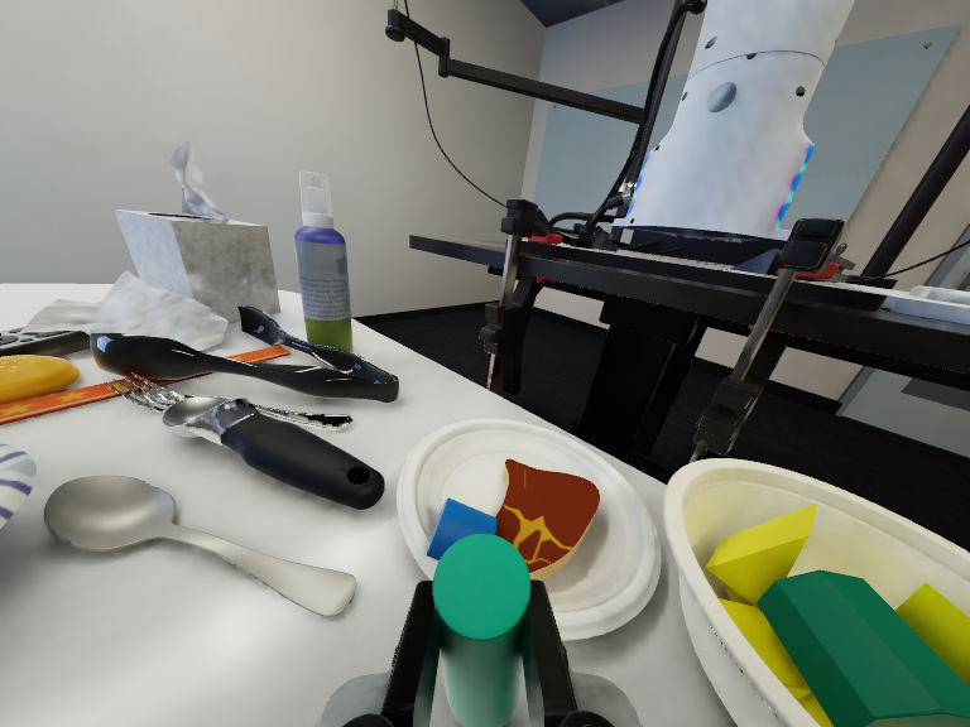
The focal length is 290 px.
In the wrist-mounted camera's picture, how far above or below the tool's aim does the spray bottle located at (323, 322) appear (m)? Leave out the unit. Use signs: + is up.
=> 0.133
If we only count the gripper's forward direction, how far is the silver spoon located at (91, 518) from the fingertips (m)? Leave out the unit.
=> 0.063
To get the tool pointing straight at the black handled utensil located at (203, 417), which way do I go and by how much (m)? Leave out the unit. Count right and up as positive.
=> [-0.188, 0.045]
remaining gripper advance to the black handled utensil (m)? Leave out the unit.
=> 0.105
